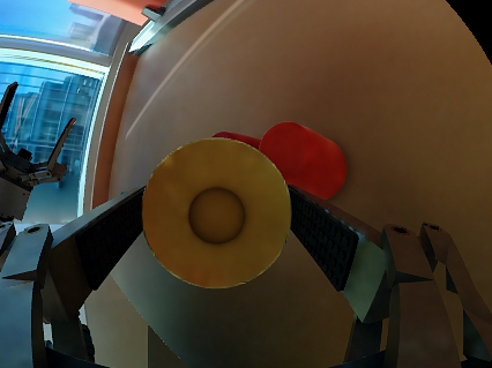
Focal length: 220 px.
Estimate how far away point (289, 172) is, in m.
0.165
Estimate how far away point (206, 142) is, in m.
0.109
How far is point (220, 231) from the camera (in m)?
0.187
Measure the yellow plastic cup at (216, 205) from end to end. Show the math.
Actual span ≈ 7.9 cm
Edges: (216, 137), (216, 288)
Span in pixels = 288 − 137 = 151 px
